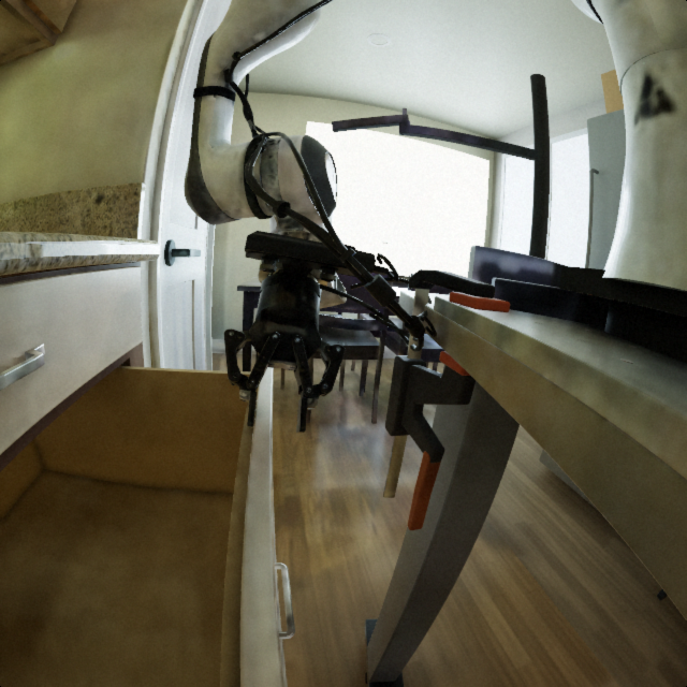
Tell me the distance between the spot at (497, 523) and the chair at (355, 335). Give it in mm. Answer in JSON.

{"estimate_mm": 1297}

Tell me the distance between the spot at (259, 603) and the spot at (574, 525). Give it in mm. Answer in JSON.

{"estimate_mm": 1460}

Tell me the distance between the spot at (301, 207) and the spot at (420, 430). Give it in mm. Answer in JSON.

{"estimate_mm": 265}

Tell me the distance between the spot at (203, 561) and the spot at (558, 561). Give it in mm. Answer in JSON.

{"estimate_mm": 1159}

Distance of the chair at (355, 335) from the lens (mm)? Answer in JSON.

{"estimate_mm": 1995}

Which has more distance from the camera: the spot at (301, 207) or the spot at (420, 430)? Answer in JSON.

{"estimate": "spot at (301, 207)"}

